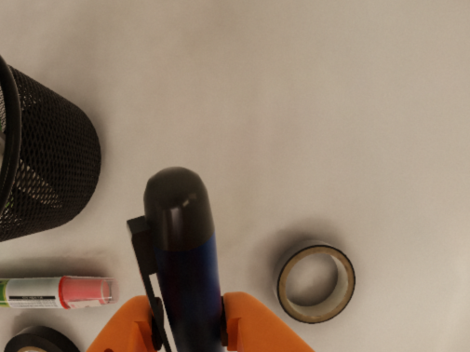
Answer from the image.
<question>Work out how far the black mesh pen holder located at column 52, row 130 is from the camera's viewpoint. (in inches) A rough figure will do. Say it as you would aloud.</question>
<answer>five inches</answer>
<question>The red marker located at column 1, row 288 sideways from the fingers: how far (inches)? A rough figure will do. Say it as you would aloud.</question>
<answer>left five inches</answer>
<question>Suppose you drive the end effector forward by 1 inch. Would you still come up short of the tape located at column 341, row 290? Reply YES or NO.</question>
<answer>YES</answer>
